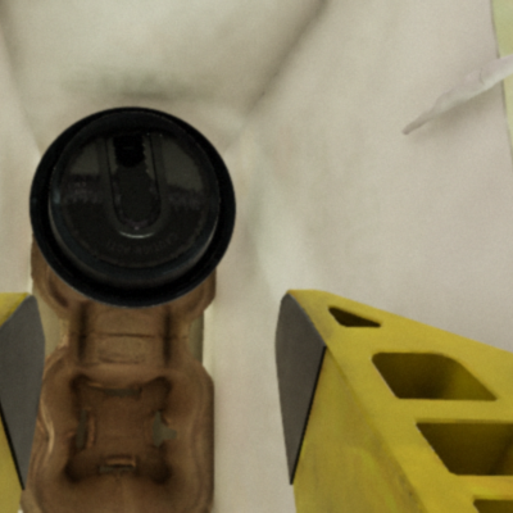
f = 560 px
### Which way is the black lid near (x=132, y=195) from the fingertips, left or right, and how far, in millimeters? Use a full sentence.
For the fingers to line up with the black lid near (x=132, y=195), the hand should shift 15 millimetres to the left.

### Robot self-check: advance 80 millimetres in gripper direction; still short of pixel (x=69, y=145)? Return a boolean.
True

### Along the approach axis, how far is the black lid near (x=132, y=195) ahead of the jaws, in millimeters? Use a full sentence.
In the pointing direction, the distance still to close between the jaws and the black lid near (x=132, y=195) is 131 millimetres.

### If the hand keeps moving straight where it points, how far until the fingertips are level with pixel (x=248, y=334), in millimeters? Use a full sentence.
Along the tool axis, pixel (x=248, y=334) sits beyond the tool tip by 101 millimetres.

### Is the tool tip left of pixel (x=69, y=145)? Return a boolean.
False

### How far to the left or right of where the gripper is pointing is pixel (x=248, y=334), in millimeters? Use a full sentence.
Relative to the jaws, the side-to-side position of pixel (x=248, y=334) is 34 millimetres to the right.

